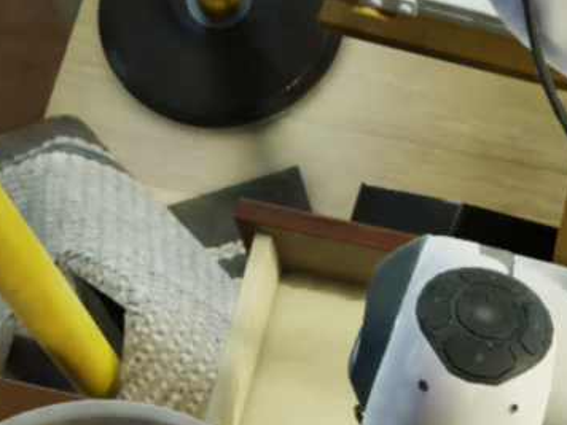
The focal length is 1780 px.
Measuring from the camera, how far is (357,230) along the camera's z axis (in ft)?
4.071

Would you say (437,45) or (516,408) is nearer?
(516,408)

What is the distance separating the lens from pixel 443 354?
0.841 meters

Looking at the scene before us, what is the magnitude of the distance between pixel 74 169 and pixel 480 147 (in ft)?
1.800

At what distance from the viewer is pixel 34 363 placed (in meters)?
2.254

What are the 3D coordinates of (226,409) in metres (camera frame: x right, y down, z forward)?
(-0.039, 0.137, 1.246)

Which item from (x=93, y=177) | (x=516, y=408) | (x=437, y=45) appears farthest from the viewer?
(x=93, y=177)

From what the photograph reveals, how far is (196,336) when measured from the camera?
2117 mm

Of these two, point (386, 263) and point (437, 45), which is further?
point (437, 45)

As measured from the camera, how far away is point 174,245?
2.227 meters

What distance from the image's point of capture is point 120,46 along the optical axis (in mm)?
2460

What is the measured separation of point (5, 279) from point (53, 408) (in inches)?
37.61

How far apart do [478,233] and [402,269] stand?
1.281 meters

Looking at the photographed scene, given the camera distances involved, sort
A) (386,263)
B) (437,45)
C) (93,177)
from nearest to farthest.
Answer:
(386,263)
(437,45)
(93,177)

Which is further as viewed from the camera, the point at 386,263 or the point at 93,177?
the point at 93,177

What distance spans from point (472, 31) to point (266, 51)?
901 millimetres

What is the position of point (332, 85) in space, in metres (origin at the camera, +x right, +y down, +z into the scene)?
(0.067, -0.176, 2.457)

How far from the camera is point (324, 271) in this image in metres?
1.326

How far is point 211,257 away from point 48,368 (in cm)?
24.6

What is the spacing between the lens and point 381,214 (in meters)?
2.258

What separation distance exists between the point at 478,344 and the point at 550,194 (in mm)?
1565

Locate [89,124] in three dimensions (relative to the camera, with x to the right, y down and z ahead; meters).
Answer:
(-0.266, -0.121, 2.467)

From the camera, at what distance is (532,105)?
2.424 m
